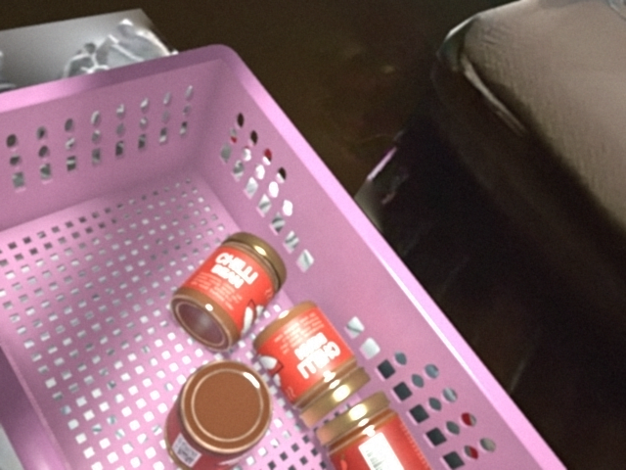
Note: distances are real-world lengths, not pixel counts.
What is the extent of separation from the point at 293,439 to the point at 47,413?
0.141 m

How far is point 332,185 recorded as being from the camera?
1.121 feet

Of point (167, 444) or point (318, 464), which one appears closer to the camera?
point (167, 444)

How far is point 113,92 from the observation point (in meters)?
0.334

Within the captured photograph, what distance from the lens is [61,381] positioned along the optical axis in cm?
32.6

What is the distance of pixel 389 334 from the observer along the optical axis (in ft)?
1.117

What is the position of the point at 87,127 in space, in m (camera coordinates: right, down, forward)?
(-0.133, -0.063, 0.341)

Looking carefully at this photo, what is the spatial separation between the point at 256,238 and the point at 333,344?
8.1 centimetres

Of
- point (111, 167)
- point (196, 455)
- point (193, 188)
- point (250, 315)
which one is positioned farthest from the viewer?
point (193, 188)

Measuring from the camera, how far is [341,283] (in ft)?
1.171

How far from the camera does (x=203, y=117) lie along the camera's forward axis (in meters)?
0.403

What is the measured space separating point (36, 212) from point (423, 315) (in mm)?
249

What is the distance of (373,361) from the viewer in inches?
14.16

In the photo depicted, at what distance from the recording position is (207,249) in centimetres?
40.2

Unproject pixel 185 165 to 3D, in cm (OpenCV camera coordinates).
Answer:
(-9.6, -5.2, 43.3)

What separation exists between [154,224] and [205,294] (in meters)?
0.092

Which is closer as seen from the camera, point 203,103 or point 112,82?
point 112,82
